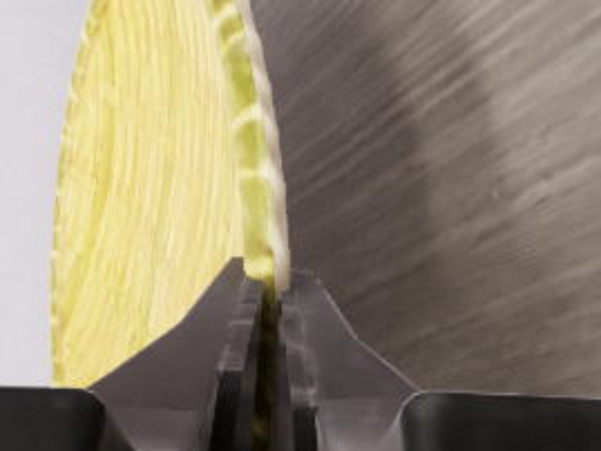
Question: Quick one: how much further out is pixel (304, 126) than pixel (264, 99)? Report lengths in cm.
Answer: 10.8 cm

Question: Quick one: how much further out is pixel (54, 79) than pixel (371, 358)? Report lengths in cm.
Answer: 37.9 cm

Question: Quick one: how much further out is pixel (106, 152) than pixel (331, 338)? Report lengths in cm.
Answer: 15.4 cm

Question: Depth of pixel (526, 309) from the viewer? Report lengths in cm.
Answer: 17.4 cm

